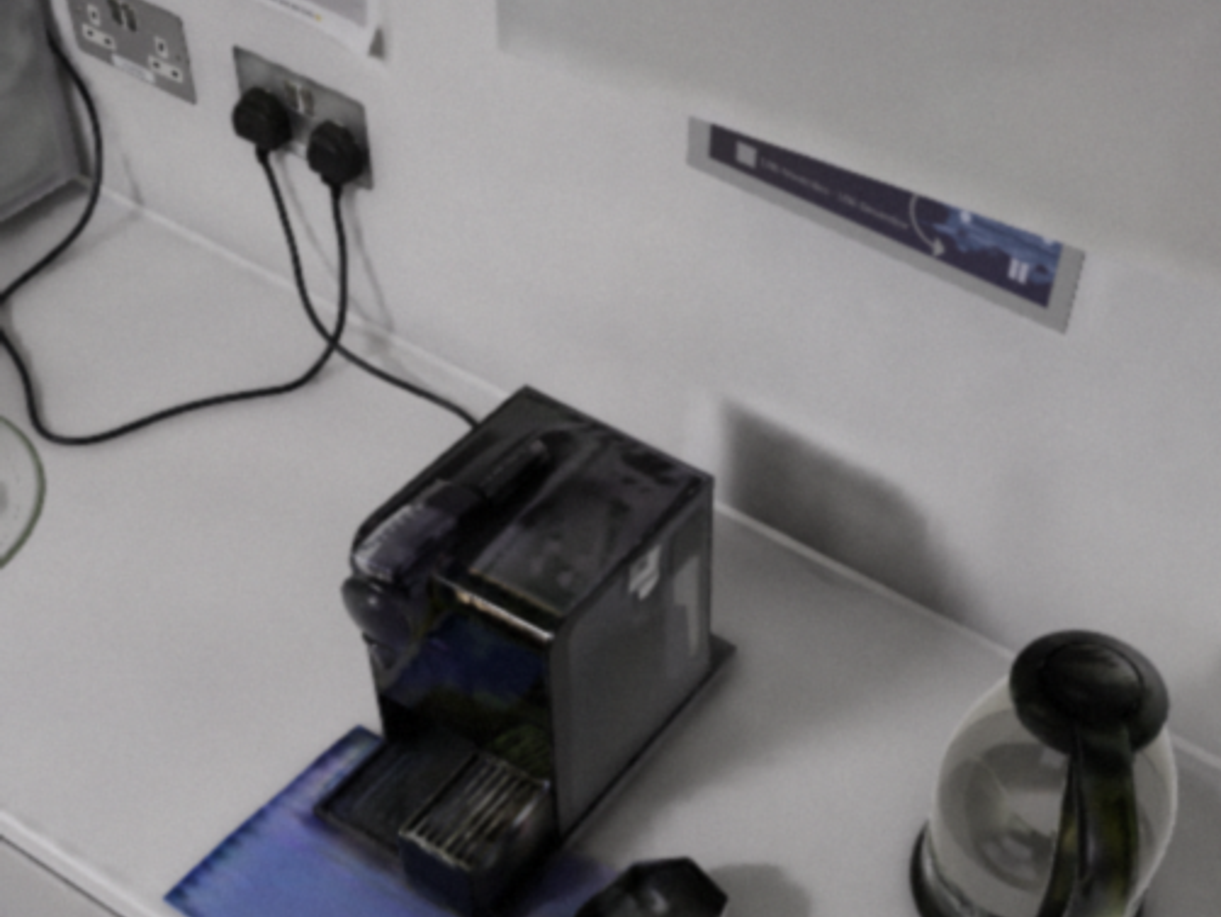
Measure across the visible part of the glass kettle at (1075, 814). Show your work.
Real size: about 16.2 cm
Opposite edges: (939, 769), (1166, 845)
Apparent size = sqrt((1166 - 939)^2 + (845 - 769)^2) = 239 px
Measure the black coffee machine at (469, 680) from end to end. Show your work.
Real size: about 37.0 cm
Opposite edges: (340, 829), (667, 454)
Apparent size = sqrt((667 - 340)^2 + (829 - 454)^2) = 498 px
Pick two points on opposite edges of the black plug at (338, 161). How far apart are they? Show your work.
Real size: about 5.2 cm
Opposite edges: (314, 129), (352, 180)
Apparent size = sqrt((352 - 314)^2 + (180 - 129)^2) = 64 px
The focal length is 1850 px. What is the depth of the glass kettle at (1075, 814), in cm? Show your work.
Distance = focal length * real size / apparent size = 1850 * 16.2 / 239 = 125.4 cm
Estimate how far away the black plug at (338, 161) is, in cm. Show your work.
Distance = focal length * real size / apparent size = 1850 * 5.2 / 64 = 150.3 cm
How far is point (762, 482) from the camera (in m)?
1.561
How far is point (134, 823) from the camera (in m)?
1.354
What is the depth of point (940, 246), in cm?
129.2
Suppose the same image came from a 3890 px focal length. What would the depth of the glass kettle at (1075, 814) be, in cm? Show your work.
Distance = focal length * real size / apparent size = 3890 * 16.2 / 239 = 263.7 cm
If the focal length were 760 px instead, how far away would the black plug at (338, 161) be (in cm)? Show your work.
Distance = focal length * real size / apparent size = 760 * 5.2 / 64 = 61.8 cm
